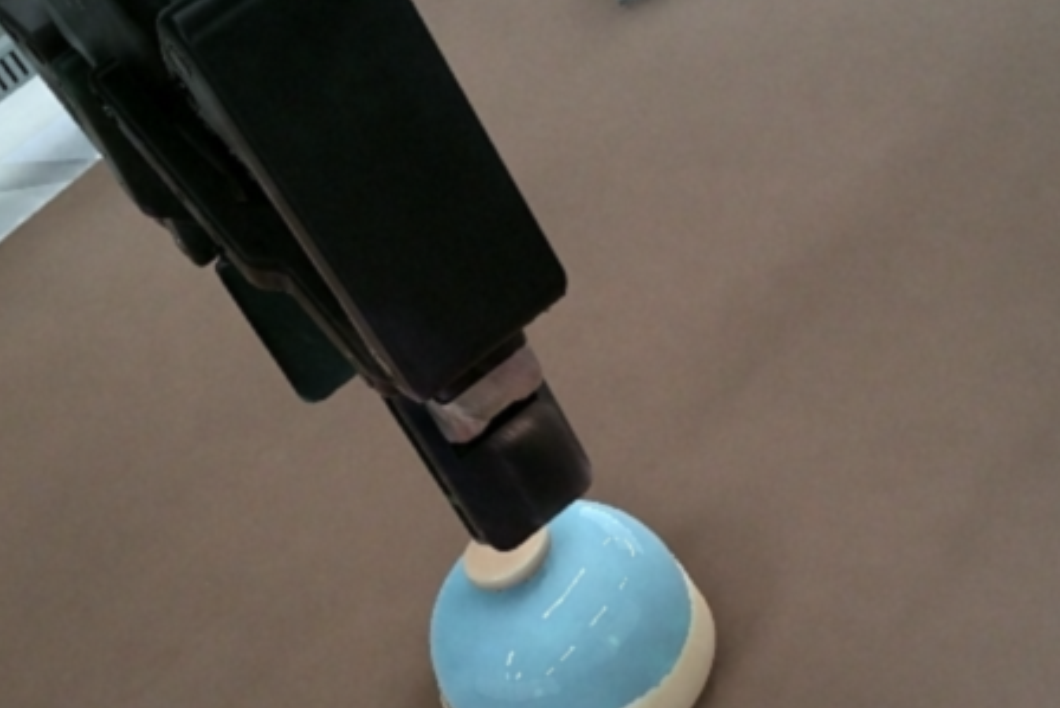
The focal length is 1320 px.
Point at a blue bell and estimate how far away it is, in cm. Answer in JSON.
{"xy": [606, 654], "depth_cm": 27.3}
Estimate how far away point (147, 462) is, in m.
0.495
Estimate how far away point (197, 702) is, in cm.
36.9
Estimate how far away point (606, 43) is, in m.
0.614
